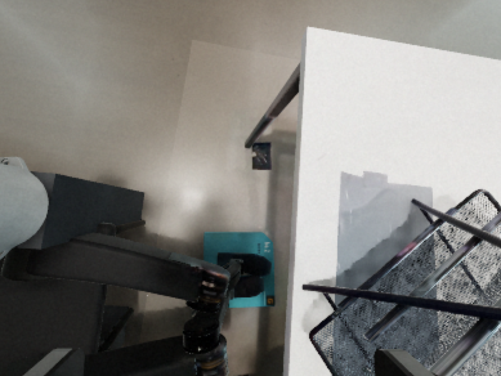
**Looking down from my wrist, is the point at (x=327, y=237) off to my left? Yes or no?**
No

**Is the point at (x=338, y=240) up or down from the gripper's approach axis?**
Down.

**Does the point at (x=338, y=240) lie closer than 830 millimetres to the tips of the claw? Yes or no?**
Yes

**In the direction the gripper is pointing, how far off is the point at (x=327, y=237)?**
Approx. 338 millimetres.

